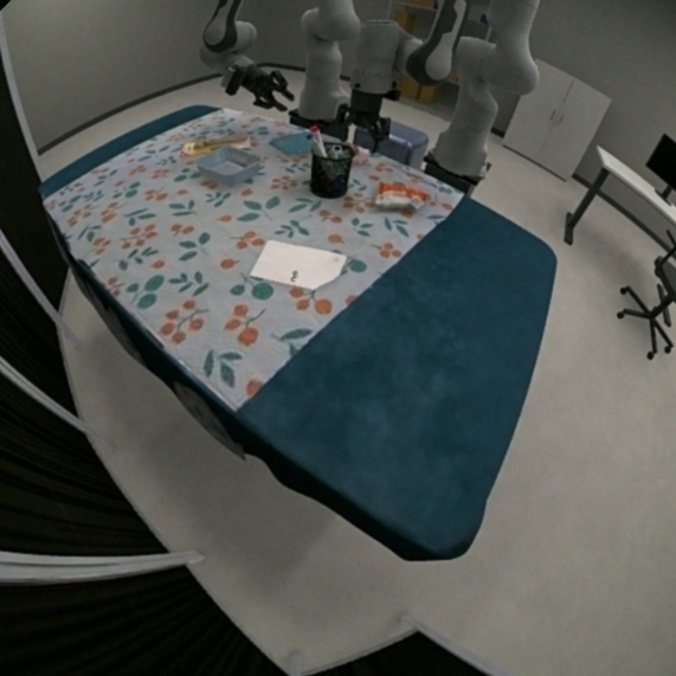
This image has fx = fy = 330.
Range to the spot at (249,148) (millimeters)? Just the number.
774
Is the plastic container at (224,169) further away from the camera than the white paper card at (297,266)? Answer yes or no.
Yes.
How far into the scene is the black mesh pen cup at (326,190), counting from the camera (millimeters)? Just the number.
642
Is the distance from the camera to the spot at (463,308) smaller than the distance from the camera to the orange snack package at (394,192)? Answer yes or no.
Yes.
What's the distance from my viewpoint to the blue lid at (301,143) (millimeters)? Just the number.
804
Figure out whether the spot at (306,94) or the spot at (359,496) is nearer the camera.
spot at (359,496)
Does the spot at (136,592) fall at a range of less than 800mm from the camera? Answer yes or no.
Yes.
